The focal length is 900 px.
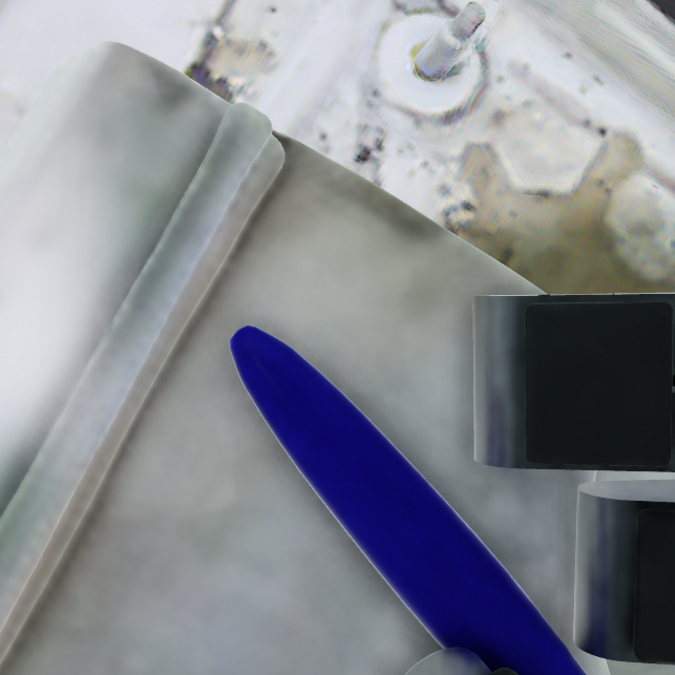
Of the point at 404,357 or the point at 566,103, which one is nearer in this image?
the point at 404,357

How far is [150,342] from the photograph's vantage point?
0.119 m

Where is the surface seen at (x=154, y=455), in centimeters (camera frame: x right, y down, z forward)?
(-2.7, 1.7, 13.3)

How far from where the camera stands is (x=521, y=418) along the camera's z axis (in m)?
0.115

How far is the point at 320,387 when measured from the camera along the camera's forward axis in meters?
0.115

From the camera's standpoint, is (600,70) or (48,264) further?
(600,70)

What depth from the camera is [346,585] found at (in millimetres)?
137

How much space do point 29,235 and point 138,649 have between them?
2.36 inches

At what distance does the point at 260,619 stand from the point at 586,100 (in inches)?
7.53

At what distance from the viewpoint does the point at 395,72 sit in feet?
0.827

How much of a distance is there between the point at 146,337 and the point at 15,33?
0.151 meters

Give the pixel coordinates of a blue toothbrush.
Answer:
(335, 464)

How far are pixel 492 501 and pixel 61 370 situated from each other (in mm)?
69

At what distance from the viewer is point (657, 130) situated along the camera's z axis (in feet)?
0.871

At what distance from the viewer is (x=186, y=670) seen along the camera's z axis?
0.131m

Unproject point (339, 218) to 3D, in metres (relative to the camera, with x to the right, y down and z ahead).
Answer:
(0.000, -0.018, 0.139)

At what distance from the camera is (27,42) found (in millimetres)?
236

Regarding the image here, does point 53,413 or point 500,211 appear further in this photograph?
point 500,211
